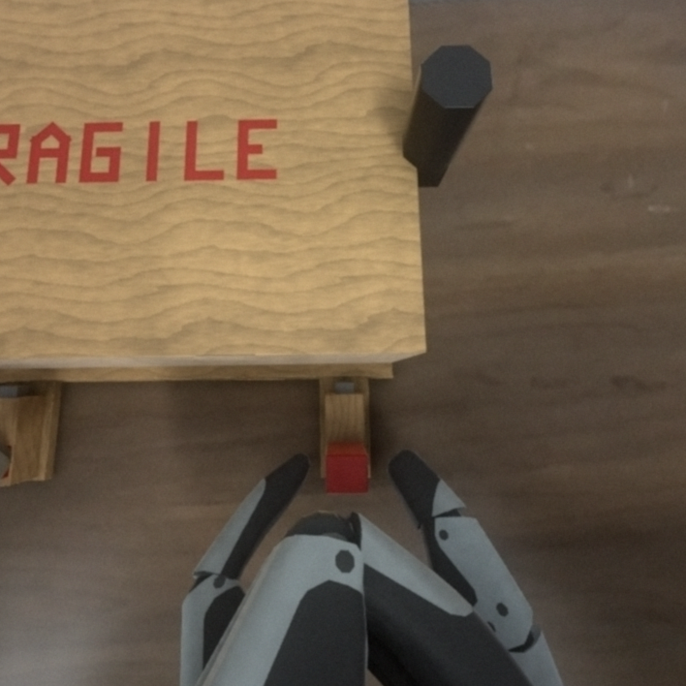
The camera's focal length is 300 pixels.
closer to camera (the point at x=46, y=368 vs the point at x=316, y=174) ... the point at x=316, y=174
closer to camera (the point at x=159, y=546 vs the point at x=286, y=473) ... the point at x=286, y=473
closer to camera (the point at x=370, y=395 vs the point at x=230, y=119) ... the point at x=230, y=119
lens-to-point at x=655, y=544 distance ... 0.167 metres
